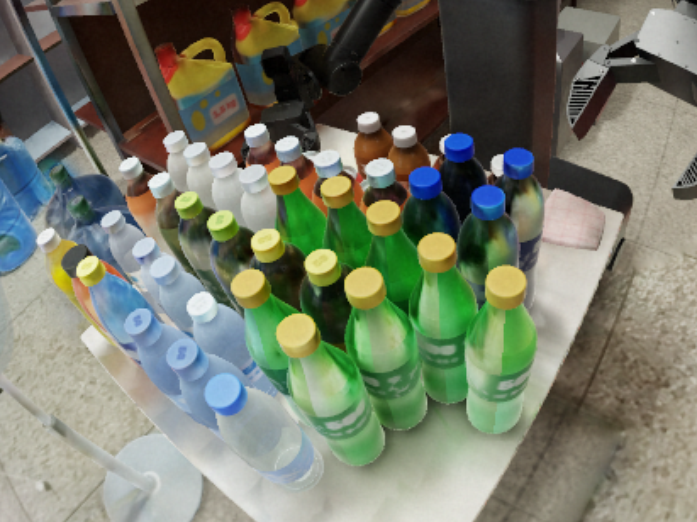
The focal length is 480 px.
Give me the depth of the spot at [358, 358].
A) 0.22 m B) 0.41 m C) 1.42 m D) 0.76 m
B
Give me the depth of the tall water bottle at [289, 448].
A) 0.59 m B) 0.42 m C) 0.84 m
B
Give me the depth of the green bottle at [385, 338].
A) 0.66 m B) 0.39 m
B
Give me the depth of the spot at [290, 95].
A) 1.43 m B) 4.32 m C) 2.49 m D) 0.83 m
D
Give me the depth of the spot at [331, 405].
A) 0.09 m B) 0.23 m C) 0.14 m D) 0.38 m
D
